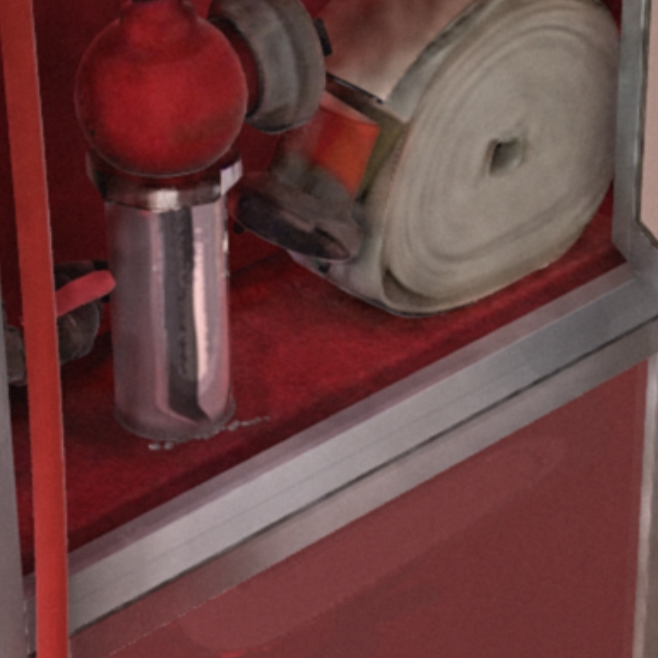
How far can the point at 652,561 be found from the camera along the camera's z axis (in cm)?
246.5

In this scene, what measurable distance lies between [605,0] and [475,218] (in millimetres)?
202

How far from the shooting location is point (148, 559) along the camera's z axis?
2030mm

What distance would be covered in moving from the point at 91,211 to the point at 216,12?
0.685 feet

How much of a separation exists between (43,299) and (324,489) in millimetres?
325

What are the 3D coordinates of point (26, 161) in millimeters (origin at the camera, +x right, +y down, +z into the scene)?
(-183, -101, 1865)

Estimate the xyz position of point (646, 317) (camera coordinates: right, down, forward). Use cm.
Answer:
(24.0, -0.8, 233.1)

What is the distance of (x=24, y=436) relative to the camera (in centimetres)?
212.9

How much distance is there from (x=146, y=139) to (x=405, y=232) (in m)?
0.27

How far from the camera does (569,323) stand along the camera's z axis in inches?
89.10

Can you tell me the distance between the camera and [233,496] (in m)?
2.07

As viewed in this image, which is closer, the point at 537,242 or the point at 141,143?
the point at 141,143

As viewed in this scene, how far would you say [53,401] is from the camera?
6.271ft

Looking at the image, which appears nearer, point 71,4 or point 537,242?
point 71,4

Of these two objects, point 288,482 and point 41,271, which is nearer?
point 41,271

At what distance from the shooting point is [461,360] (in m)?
2.20

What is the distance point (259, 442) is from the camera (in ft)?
6.95
